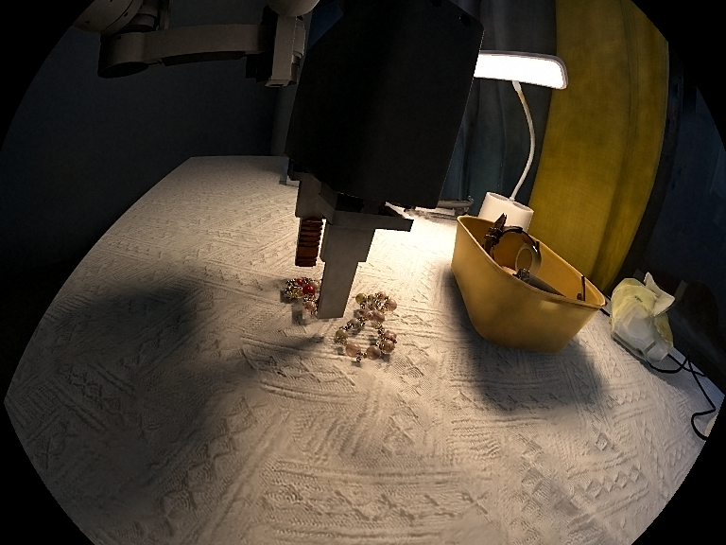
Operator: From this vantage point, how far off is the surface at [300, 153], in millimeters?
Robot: around 130 millimeters
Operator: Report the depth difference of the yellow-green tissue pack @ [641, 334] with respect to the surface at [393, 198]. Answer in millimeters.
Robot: around 73 millimeters
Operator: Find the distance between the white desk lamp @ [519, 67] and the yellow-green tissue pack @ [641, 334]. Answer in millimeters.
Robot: around 332 millimeters
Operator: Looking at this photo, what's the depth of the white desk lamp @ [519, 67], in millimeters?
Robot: around 207 millimeters
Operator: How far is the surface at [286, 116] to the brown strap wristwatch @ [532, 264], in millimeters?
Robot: around 1800 millimeters
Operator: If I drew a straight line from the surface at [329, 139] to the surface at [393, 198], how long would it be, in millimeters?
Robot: around 33 millimeters
